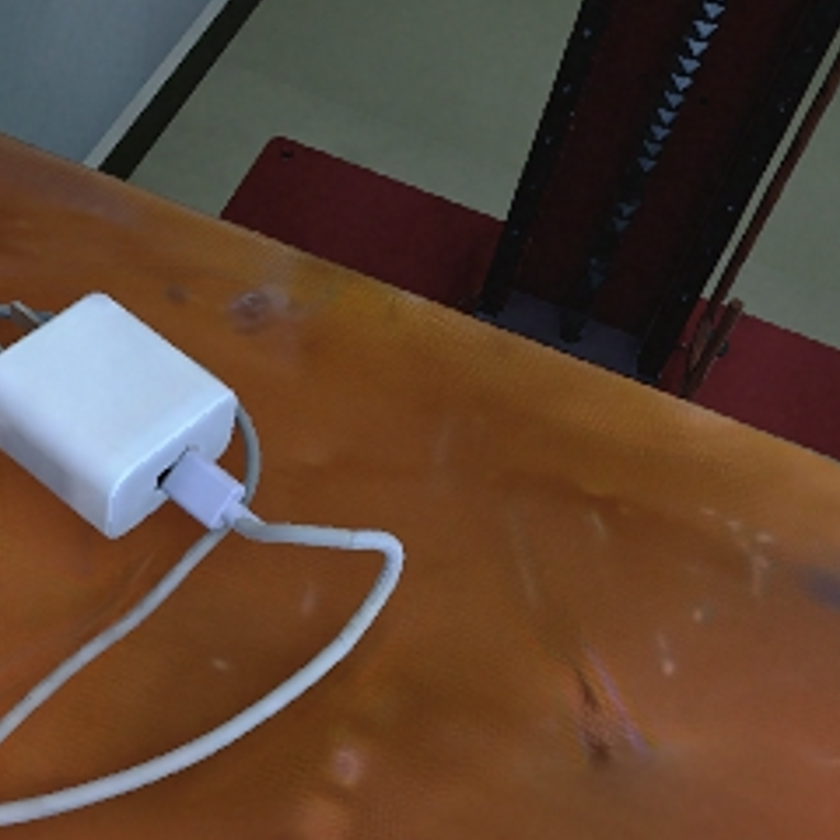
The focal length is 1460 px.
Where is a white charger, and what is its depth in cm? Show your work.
Pixel: (89, 439)
Edge pixels: (29, 471), (147, 329)
Size in pixels = sqrt((147 - 29)^2 + (471 - 329)^2) = 185 px
Physical size: about 4.3 cm
Distance from the camera = focal length * physical size / size in pixels = 1460 * 4.3 / 185 = 33.9 cm
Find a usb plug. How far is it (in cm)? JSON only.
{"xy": [201, 474], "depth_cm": 32.8}
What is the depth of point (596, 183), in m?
0.97
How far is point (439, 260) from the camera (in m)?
1.14
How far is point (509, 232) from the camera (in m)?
0.97
